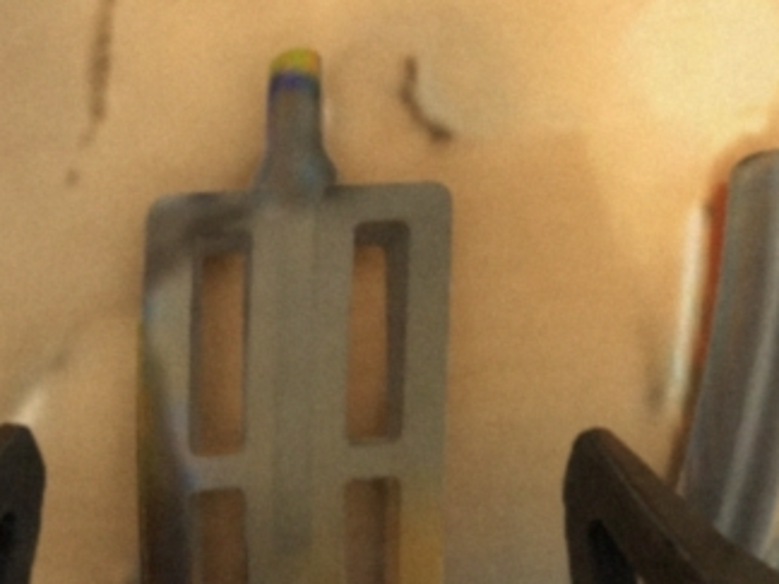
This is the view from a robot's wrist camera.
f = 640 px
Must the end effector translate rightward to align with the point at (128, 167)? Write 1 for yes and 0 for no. 0
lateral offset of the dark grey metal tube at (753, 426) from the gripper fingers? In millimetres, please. Right 103 mm.
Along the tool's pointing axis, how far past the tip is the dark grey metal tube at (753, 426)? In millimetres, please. About 11 mm.
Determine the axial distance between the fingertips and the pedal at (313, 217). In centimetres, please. About 4.1 cm.
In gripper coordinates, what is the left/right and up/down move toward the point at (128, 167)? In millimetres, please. Left 43 mm / up 17 mm.
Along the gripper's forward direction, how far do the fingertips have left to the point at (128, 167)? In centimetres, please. About 7.0 cm.
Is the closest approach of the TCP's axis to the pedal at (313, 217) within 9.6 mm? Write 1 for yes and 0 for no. 0
